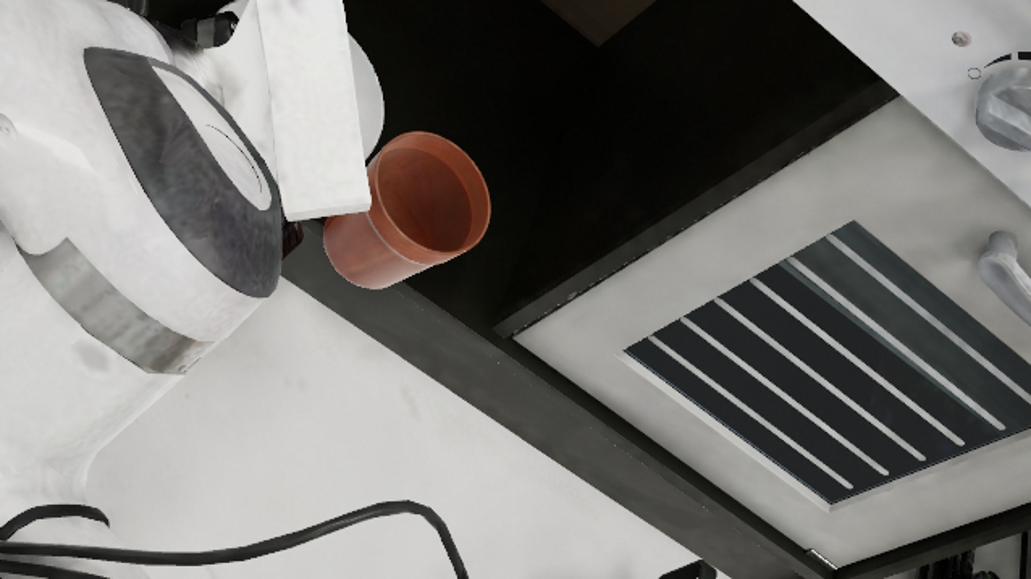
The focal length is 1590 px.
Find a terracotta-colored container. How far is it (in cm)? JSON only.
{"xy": [372, 246], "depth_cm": 89.1}
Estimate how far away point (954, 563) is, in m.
1.233
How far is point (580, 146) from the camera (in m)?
1.045
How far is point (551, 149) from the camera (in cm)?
107.7
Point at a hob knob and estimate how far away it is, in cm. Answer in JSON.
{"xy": [1017, 97], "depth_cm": 71.1}
